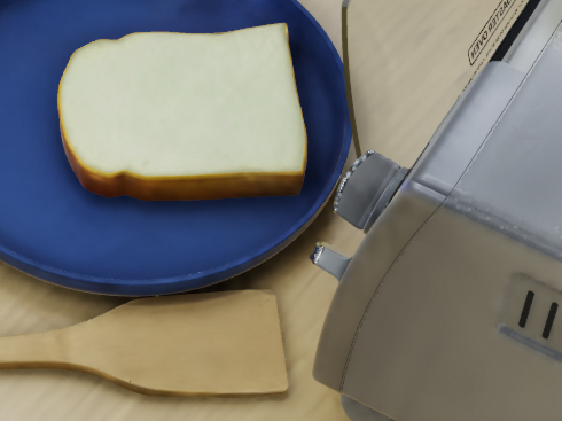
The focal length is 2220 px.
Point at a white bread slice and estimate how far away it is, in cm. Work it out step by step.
Location: (225, 102)
Edges: (59, 124), (301, 108)
Size in pixels = sqrt((301 - 59)^2 + (124 - 108)^2) = 243 px
Actual size ≈ 13.3 cm
Depth = focal length * actual size / size in pixels = 2220 * 13.3 / 243 = 121.5 cm
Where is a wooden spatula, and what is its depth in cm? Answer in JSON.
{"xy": [170, 350], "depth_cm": 113.3}
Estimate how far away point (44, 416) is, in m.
1.113
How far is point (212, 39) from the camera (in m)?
1.242
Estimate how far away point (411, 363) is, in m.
0.995
